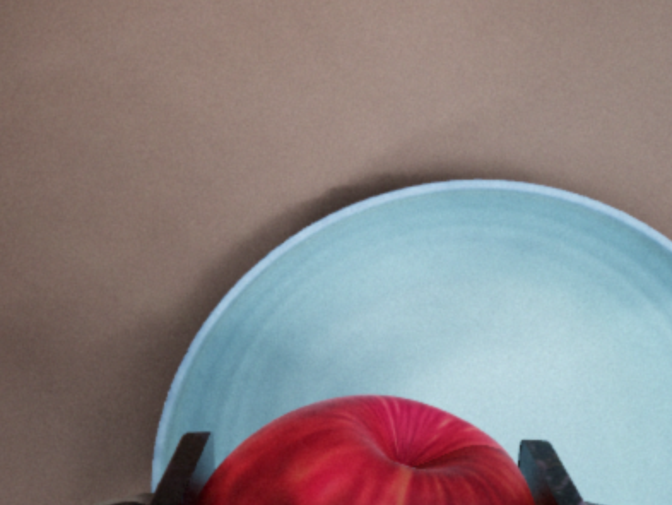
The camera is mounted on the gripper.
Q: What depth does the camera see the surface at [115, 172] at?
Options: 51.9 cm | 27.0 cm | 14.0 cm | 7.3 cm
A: 27.0 cm
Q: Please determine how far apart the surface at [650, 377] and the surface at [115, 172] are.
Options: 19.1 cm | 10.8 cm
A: 19.1 cm
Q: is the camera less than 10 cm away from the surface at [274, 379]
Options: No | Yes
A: No
